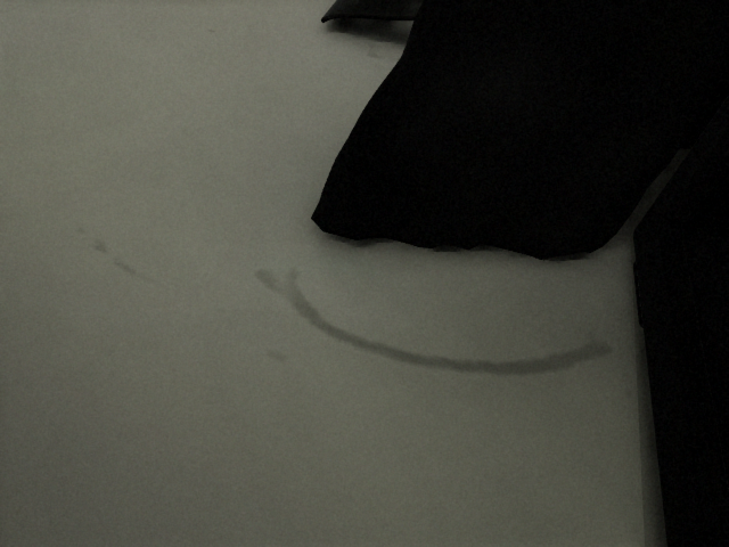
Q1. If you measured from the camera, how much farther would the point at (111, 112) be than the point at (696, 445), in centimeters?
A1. approximately 13.6 cm

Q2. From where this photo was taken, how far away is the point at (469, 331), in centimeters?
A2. approximately 24.3 cm

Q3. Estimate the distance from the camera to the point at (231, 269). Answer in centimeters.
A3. approximately 25.4 cm

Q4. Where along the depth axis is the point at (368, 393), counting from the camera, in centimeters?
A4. approximately 22.2 cm

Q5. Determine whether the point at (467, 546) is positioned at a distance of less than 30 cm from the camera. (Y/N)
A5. Y

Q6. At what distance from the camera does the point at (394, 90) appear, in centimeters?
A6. approximately 22.7 cm

